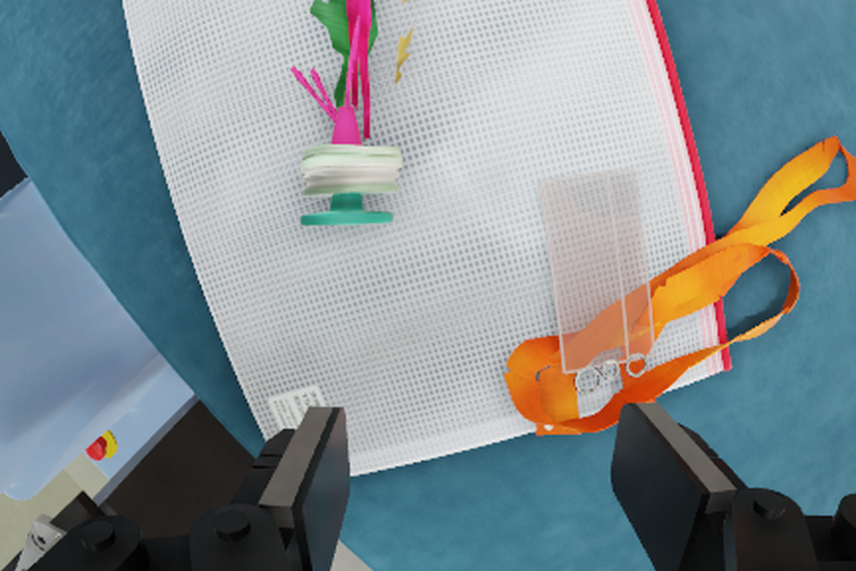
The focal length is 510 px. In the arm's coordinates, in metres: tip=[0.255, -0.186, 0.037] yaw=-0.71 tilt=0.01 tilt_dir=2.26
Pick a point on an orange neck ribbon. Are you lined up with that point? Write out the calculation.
Orange neck ribbon: at (532, 398)
Where the gripper would land: (458, 300)
Error right in the picture: about 0.034 m
Error up in the picture: about -0.042 m
Picture right, in the arm's axes = (cos(yaw), sin(yaw)) = (cos(-0.71), sin(-0.71)) = (0.758, -0.652)
Picture up, in the arm's axes = (-sin(yaw), cos(yaw)) = (0.652, 0.758)
Move = error right * picture right + error up * picture up = 0.034 * (0.758, -0.652) + (-0.042) * (0.652, 0.758) = (-0.002, -0.054) m
Target = tip + move = (0.255, -0.186) + (-0.002, -0.054) = (0.253, -0.240) m
Distance to move = sqrt((-0.002)^2 + (-0.054)^2) = 0.054 m
Lined up (within 0.02 m)? 0.054 >= 0.02, so no
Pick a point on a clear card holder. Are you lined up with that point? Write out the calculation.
Clear card holder: at (605, 218)
Where the gripper would land: (458, 300)
Error right in the picture: about 0.065 m
Error up in the picture: about 0.039 m
Picture right, in the arm's axes = (cos(yaw), sin(yaw)) = (cos(-0.71), sin(-0.71)) = (0.758, -0.652)
Picture up, in the arm's axes = (-sin(yaw), cos(yaw)) = (0.652, 0.758)
Move = error right * picture right + error up * picture up = 0.065 * (0.758, -0.652) + 0.039 * (0.652, 0.758) = (0.075, -0.013) m
Target = tip + move = (0.255, -0.186) + (0.075, -0.013) = (0.330, -0.199) m
Distance to move = sqrt(0.075^2 + (-0.013)^2) = 0.076 m
Lined up (within 0.02 m)? 0.076 >= 0.02, so no
